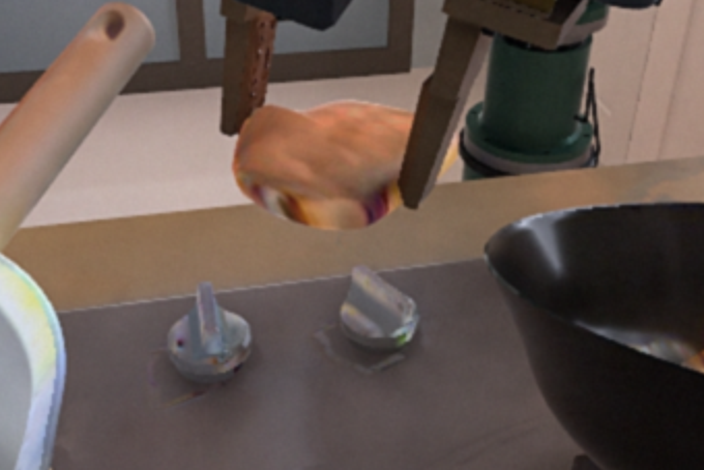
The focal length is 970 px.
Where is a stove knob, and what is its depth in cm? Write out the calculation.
Pixel: (226, 342)
Opposite edges: (176, 365), (233, 313)
Size in the image = sqrt((233 - 176)^2 + (365 - 313)^2) = 77 px
Physical size ≈ 4.1 cm
Distance from the camera = focal length * physical size / size in the image = 970 * 4.1 / 77 = 51.6 cm
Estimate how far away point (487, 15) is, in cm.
21.7
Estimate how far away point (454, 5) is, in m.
0.22
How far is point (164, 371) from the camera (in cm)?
49.6
